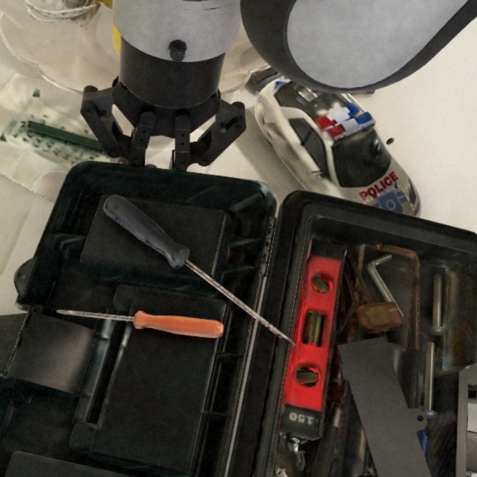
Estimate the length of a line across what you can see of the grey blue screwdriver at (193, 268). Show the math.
Physical size ≈ 17.5 cm
Opposite edges: (106, 198), (289, 344)
Size in pixels = √((289 - 106)² + (344 - 198)²) = 234 px
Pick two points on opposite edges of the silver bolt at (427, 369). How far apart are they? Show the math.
Physical size ≈ 5.5 cm
Opposite edges: (426, 342), (430, 418)
Size in pixels = √((430 - 426)² + (418 - 342)²) = 76 px
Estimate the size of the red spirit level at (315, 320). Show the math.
Physical size ≈ 14.4 cm
Opposite edges: (300, 437), (326, 241)
Size in pixels = √((326 - 300)² + (437 - 241)²) = 198 px
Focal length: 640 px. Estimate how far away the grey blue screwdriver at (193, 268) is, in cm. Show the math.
Distance from the camera = focal length · physical size / size in pixels = 640 · 17.5 / 234 = 47.9 cm
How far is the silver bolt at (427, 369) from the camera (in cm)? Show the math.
Distance from the camera = focal length · physical size / size in pixels = 640 · 5.5 / 76 = 46.3 cm
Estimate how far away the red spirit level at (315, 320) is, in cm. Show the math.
Distance from the camera = focal length · physical size / size in pixels = 640 · 14.4 / 198 = 46.5 cm
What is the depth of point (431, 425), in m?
0.44
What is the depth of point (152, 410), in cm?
43.1
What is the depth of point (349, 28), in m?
0.28
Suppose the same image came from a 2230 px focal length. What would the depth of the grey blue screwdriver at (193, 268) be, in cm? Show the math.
Distance from the camera = focal length · physical size / size in pixels = 2230 · 17.5 / 234 = 166.8 cm
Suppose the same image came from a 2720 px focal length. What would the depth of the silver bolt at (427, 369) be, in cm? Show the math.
Distance from the camera = focal length · physical size / size in pixels = 2720 · 5.5 / 76 = 196.8 cm
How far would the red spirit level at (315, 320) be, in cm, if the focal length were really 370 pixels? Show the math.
Distance from the camera = focal length · physical size / size in pixels = 370 · 14.4 / 198 = 26.9 cm
